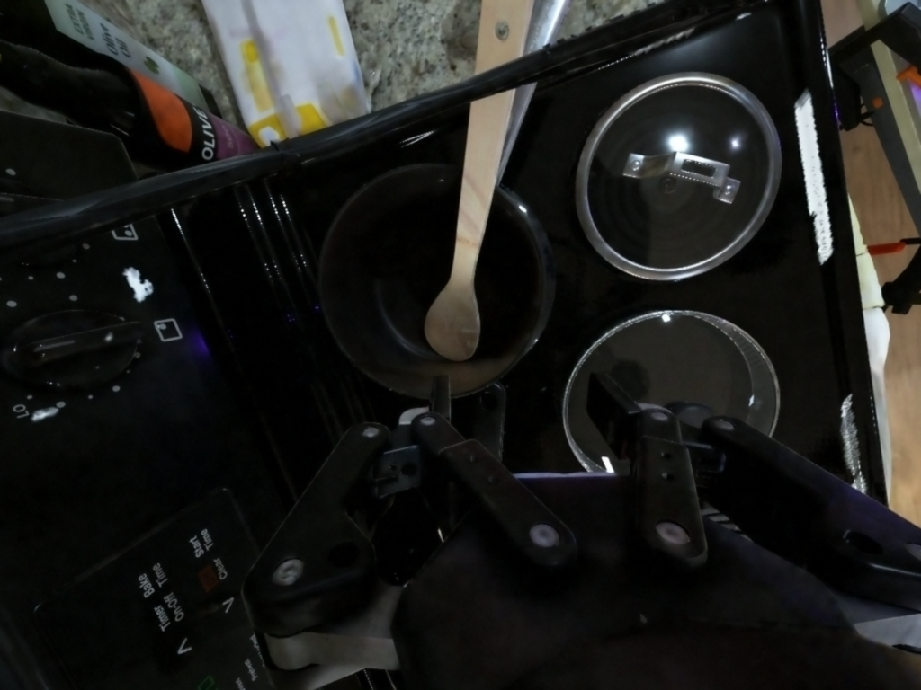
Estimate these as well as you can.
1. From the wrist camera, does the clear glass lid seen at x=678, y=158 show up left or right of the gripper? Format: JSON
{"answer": "right"}
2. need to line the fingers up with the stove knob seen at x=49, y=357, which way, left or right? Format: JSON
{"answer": "left"}
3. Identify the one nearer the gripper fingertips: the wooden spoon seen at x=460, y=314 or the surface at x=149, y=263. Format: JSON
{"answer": "wooden spoon seen at x=460, y=314"}
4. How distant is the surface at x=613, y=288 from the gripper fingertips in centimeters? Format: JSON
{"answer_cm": 25.5}
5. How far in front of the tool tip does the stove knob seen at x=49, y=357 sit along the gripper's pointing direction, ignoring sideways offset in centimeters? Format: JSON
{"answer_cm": 1.7}
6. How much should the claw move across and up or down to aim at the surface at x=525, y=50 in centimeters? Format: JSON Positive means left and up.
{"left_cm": -2.0, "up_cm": 18.3}
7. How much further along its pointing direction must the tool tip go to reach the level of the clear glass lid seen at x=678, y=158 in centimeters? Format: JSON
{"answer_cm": 16.1}
